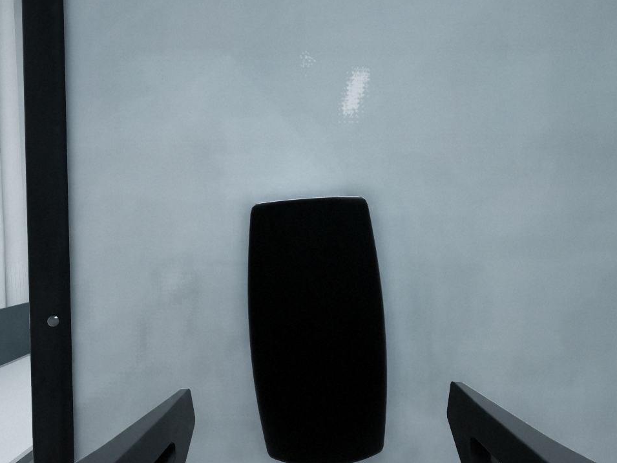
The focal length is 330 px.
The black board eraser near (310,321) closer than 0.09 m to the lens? no
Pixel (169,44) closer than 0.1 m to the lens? no
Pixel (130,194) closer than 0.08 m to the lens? no
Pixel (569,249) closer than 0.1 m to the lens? no
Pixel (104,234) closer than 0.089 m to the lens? no
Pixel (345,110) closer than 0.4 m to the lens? yes
